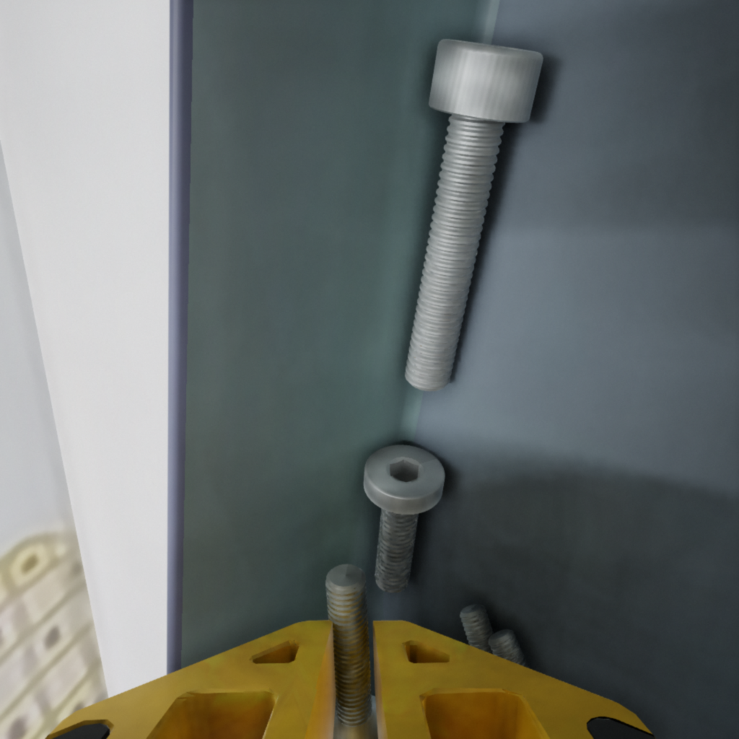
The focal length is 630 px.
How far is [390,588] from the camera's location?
0.110 metres

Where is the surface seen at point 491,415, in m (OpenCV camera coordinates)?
(0.018, 0.007, 0.094)

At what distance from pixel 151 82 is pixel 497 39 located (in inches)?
3.31

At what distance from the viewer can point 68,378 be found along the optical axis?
19.7cm

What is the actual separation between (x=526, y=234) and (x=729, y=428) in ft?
0.113

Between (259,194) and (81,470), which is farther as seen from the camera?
(81,470)

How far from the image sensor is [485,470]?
0.097 metres

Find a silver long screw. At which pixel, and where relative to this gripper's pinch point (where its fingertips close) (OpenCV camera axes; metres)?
[480, 82], offset (0.015, -0.073, -0.022)

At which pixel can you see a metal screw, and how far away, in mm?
(390,488), 95 mm

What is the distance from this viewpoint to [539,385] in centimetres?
8.8

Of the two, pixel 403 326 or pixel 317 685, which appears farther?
pixel 403 326

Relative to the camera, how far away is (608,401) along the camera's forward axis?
0.082 meters

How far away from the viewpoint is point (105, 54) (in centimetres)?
14.1

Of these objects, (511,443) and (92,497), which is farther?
(92,497)

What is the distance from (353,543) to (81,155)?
0.396 feet

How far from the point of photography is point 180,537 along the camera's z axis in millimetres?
83

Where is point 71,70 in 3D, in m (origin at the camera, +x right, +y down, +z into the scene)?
(-0.072, -0.073, 0.152)

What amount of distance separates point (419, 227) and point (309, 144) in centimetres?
2.3

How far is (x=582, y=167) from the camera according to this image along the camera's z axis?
0.077 metres
